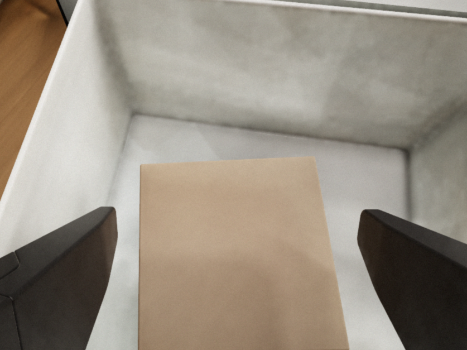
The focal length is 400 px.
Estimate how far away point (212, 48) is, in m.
0.15
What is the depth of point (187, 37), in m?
0.15
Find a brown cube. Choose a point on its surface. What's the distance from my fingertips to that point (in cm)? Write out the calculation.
Where the fingertips would meet: pixel (235, 226), depth ≈ 11.1 cm
Brown cube: pixel (239, 226), depth ≈ 12.4 cm
Forward = object depth - fingertip depth = 12.4 - 11.1 = 1.3 cm
Right of the fingertips ≈ 0.3 cm
Down from the fingertips ≈ 0.2 cm
Total distance = sqrt(forward^2 + right^2 + down^2) = sqrt(1.3^2 + 0.3^2 + 0.2^2) = 1.3 cm
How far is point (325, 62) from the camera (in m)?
0.15
